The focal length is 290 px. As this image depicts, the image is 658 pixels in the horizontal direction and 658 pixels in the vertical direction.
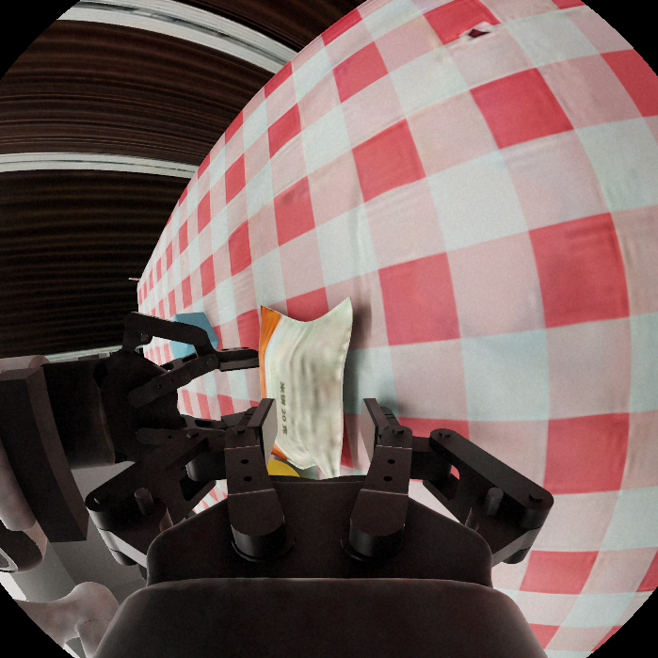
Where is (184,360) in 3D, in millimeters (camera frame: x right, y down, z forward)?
(-106, 23, 190)

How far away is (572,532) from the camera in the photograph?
0.079 m

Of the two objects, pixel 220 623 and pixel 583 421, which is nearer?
pixel 220 623

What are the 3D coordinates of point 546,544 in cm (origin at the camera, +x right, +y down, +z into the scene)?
(11.4, 11.3, 8.8)

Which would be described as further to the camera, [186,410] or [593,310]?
[186,410]

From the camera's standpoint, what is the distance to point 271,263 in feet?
0.708

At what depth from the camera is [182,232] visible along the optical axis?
364mm

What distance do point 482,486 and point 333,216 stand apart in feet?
0.524

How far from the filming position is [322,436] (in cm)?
16.2

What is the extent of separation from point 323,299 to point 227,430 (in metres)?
0.104

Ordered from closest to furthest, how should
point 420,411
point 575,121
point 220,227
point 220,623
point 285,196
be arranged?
1. point 220,623
2. point 575,121
3. point 420,411
4. point 285,196
5. point 220,227

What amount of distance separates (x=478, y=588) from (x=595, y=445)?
0.113m

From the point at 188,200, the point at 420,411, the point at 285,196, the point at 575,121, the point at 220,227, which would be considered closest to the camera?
the point at 575,121

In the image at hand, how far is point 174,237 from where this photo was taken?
392 millimetres

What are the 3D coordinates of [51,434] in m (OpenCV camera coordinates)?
(-0.136, 0.051, 0.086)

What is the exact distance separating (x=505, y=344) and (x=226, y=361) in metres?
0.173

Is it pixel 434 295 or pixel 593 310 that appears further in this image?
pixel 434 295

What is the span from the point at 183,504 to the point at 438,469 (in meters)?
0.097

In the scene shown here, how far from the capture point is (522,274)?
0.328 ft

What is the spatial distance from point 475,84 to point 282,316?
188mm

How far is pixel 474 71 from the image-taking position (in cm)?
9.1

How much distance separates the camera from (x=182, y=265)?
1.208 feet

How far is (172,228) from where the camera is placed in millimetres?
399
